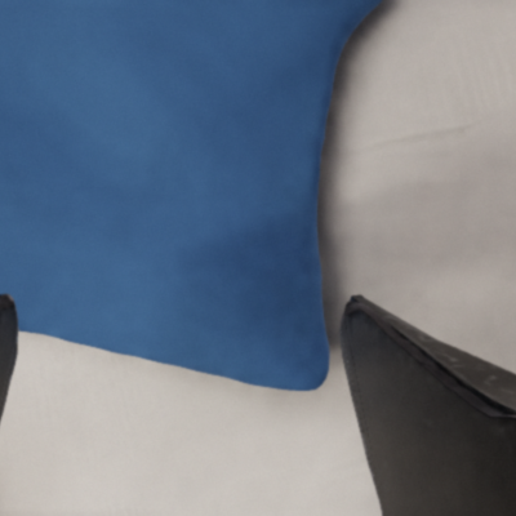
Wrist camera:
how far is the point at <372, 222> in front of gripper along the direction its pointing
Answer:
3.4 inches.
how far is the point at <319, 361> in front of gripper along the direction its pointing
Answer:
0.9 inches.
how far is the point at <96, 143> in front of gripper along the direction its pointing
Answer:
4.5 inches.
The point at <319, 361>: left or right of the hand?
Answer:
Right.
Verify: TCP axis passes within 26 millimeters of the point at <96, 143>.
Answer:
No.
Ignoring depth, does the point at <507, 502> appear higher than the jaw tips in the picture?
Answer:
No.
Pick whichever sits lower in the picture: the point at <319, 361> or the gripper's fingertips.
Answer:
The point at <319, 361>.
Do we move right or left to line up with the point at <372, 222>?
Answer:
Right.
